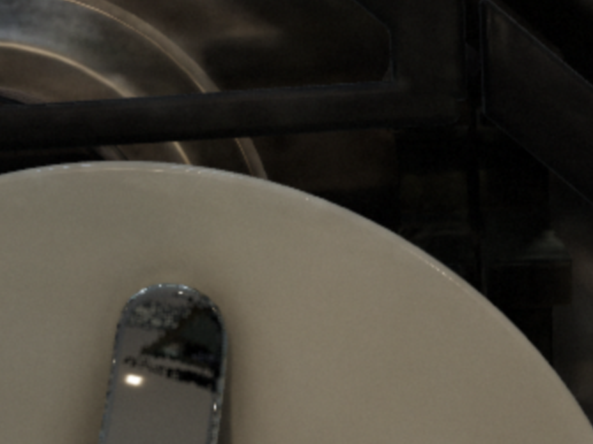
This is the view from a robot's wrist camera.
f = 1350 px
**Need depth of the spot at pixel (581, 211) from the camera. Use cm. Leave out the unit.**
31.4

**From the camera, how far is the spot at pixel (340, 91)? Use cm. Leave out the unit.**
25.1

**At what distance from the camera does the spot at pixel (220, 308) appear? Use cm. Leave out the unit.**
24.7

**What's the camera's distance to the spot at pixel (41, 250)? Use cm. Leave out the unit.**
24.8

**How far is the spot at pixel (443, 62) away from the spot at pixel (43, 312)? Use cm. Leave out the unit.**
8.7

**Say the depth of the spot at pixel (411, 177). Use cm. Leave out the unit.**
28.1

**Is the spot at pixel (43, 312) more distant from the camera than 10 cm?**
Yes.

